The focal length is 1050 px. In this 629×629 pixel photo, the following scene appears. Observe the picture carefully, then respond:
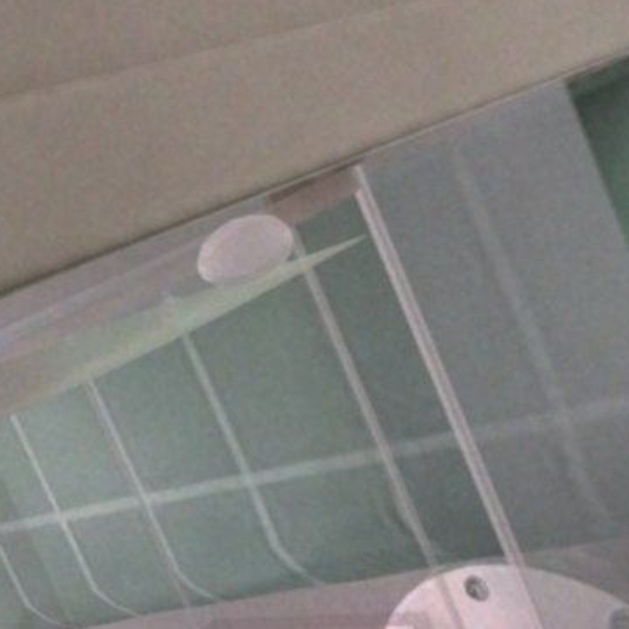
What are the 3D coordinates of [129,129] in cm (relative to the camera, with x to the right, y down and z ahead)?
(-1.3, -1.3, 7.2)

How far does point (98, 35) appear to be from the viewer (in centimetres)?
7.3

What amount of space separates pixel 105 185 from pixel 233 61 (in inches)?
0.68

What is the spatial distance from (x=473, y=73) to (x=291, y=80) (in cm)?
2.6

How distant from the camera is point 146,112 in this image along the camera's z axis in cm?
7.3

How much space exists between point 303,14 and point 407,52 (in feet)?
0.040

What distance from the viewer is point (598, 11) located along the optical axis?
0.413 ft

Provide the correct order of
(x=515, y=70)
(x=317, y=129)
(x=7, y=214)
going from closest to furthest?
(x=7, y=214)
(x=317, y=129)
(x=515, y=70)

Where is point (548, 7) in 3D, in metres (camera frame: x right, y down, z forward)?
(0.025, -0.033, 0.117)

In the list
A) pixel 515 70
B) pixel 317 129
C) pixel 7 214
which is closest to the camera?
pixel 7 214

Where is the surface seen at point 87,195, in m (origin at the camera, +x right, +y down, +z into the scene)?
(-0.015, -0.008, 0.068)

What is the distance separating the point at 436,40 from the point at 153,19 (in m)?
0.033

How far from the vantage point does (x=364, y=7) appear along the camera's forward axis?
0.095 m

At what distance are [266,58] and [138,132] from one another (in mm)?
16

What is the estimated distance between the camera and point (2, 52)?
6.7 centimetres

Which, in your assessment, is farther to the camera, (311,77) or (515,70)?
(515,70)

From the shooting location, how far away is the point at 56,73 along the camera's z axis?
0.070 meters

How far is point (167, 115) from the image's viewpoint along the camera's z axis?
7.4cm

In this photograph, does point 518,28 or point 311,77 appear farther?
point 518,28

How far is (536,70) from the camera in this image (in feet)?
0.369

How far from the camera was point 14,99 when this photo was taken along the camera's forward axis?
0.066 m

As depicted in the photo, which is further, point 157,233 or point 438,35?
point 438,35
